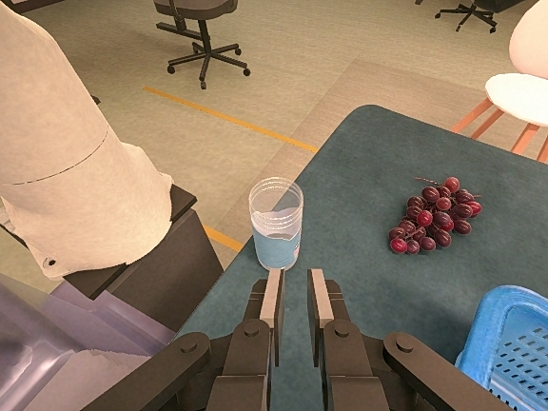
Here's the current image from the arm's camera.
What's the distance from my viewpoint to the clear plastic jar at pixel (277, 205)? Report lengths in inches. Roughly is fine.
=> 12 inches
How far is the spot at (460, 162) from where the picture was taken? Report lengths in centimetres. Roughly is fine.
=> 43 centimetres
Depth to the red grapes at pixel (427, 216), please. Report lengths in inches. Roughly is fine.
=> 13 inches
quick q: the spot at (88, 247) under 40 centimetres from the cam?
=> yep
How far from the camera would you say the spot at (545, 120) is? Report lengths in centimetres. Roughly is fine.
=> 97 centimetres
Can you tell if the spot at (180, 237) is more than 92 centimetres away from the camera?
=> nope
